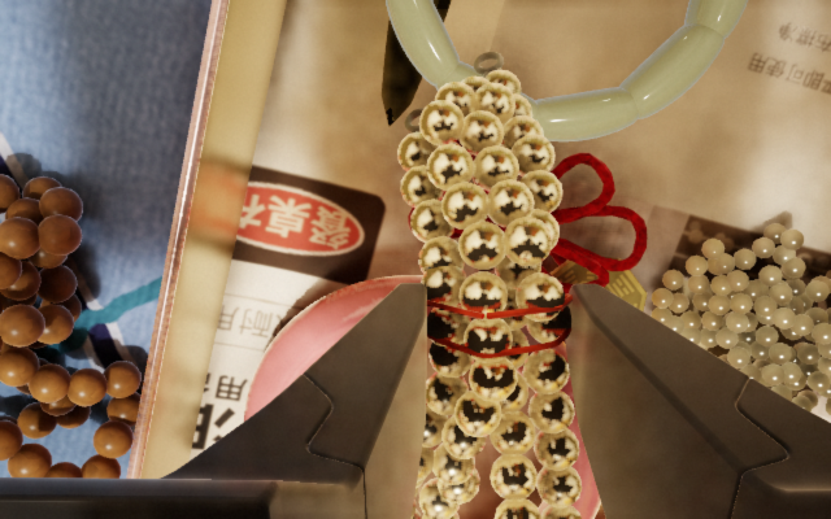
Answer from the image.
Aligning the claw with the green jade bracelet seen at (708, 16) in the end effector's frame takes 4.0 centimeters right and 3.9 centimeters up.
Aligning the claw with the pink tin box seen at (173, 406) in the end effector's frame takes 5.6 centimeters left and 2.7 centimeters down.
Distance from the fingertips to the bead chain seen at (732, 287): 6.3 centimeters.
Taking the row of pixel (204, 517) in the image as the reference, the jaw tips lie above it.
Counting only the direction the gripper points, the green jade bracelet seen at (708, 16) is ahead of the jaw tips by 3.7 centimeters.
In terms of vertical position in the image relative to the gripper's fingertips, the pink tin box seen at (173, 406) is further down.
